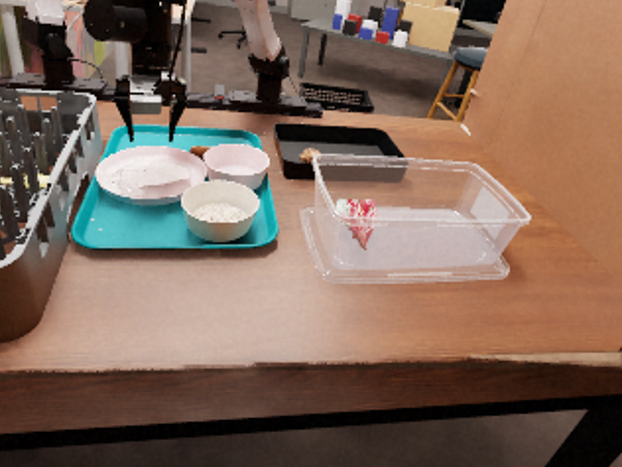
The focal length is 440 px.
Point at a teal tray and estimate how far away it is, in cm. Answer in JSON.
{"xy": [138, 233], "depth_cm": 66.8}
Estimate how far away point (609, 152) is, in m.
0.783
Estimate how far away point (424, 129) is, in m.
1.221
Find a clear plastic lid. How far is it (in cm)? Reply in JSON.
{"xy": [481, 272], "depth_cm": 70.0}
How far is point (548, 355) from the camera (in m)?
0.584
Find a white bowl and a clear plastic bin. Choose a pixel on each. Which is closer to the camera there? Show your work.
White bowl: pixel (241, 196), depth ≈ 74.1 cm
Clear plastic bin: pixel (408, 198), depth ≈ 81.7 cm
Compare the depths: 74.1 < 81.7
Answer: white bowl
